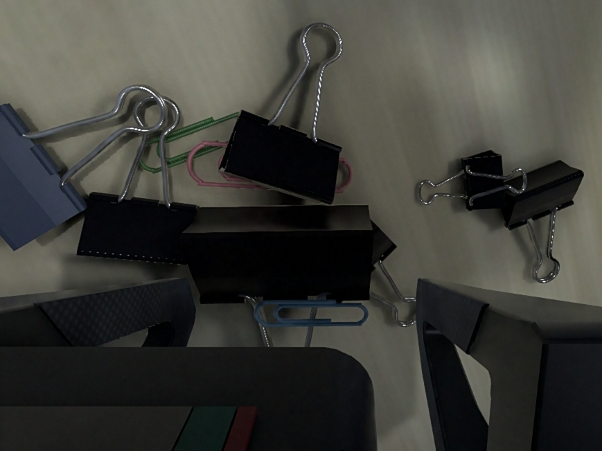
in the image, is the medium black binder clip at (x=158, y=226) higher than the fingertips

Yes.

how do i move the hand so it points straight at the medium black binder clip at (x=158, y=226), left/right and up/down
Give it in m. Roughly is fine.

Roughly 0.04 meters left and 0.02 meters up.

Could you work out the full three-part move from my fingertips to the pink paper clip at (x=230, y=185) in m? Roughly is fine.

Roughly 0.02 meters left, 0.03 meters up and 0.02 meters forward.

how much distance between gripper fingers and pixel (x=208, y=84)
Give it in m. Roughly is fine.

Approximately 0.07 meters.

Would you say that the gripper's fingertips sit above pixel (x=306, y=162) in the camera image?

No.

